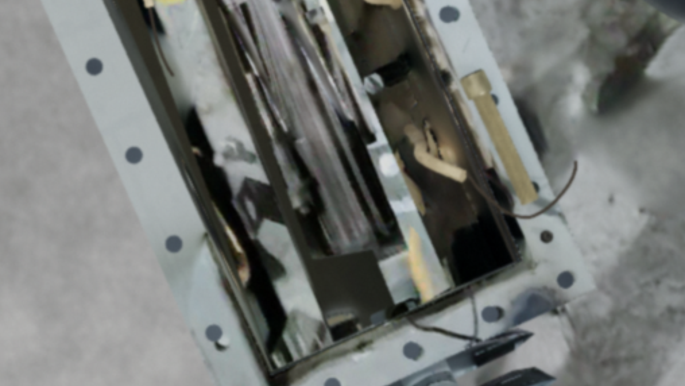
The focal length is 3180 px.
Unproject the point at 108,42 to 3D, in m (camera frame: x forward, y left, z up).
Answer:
(2.694, 0.198, 0.127)

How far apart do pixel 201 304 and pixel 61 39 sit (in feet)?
0.831

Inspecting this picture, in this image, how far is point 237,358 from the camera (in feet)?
8.808

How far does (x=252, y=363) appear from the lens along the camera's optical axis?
2684mm

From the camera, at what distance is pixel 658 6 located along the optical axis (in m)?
3.169

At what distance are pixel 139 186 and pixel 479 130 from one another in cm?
29.1

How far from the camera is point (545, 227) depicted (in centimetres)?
268.1

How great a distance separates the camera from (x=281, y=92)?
2.763m

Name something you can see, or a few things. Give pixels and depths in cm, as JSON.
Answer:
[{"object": "brass stud", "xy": [514, 170], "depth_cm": 266.4}, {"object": "grey rectangular metal housing", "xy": [359, 370], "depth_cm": 268.2}]

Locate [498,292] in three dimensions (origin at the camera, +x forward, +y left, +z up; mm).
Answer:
(2680, -131, -83)

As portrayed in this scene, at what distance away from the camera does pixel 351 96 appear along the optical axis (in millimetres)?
2764

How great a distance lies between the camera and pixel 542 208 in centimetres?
268.1

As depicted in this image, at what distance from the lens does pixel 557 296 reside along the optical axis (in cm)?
267.9

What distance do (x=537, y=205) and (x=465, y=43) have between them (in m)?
0.149

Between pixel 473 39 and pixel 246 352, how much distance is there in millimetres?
327
